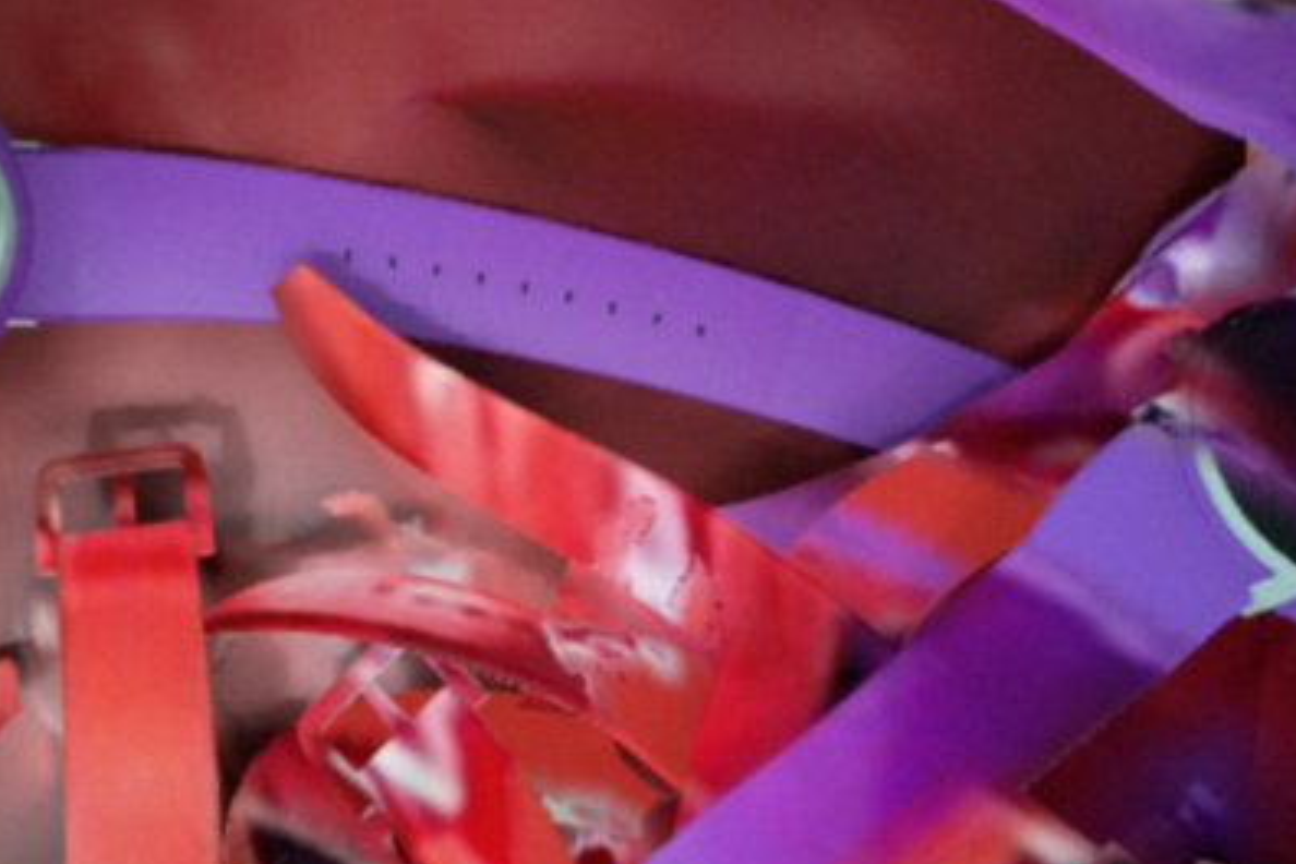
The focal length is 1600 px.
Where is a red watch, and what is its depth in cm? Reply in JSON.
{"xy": [155, 705], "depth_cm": 18.4}
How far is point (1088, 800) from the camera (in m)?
0.18
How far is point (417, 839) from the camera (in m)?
0.19
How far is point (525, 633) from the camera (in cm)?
18.7
